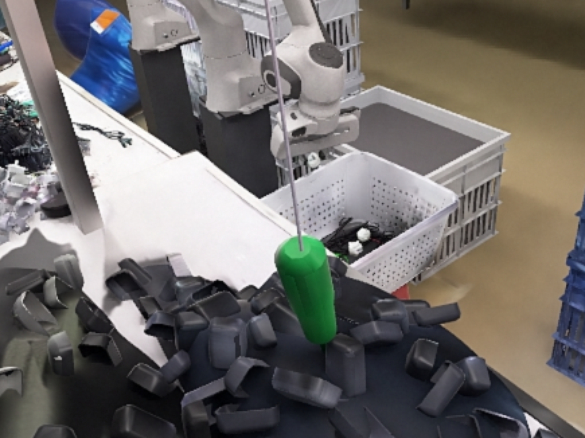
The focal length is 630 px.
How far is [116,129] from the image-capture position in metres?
1.585

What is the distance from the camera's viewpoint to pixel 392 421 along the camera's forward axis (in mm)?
738

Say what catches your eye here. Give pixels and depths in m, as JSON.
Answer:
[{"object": "white plastic basket", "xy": [366, 163], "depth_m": 1.839}]

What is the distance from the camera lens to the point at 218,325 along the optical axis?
0.788m

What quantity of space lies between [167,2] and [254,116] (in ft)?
4.308

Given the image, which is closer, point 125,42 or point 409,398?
point 409,398

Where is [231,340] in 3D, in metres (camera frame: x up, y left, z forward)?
(-0.151, 0.075, 0.786)

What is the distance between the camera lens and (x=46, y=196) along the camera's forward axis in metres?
1.248

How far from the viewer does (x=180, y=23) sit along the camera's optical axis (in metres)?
2.075

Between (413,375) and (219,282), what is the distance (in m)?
0.305

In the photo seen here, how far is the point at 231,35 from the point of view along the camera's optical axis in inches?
59.44

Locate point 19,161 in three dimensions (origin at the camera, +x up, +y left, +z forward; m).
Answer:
(0.128, 0.611, 1.402)

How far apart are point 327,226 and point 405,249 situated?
0.359 m

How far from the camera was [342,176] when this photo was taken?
184.4 centimetres

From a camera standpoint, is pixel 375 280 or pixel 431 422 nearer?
pixel 431 422

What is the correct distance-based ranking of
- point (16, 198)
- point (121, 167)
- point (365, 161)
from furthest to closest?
point (365, 161), point (121, 167), point (16, 198)

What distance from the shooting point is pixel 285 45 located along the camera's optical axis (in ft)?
4.211

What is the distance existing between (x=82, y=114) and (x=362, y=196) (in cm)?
82.6
